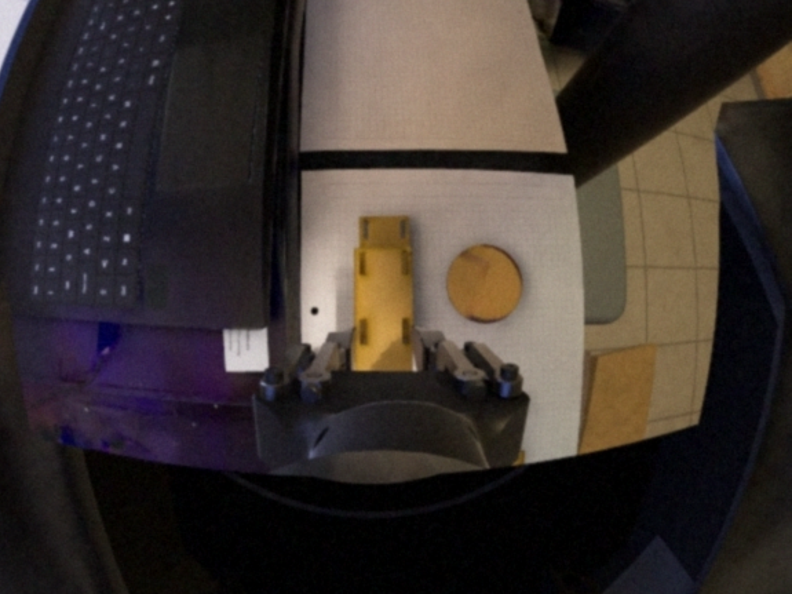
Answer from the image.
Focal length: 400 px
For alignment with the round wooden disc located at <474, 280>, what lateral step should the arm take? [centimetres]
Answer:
6.5 right
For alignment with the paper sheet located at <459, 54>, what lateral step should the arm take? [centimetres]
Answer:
6.7 right
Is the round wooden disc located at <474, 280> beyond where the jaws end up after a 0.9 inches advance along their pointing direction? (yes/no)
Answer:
Yes
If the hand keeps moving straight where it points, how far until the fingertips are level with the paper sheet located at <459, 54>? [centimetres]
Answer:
8.9
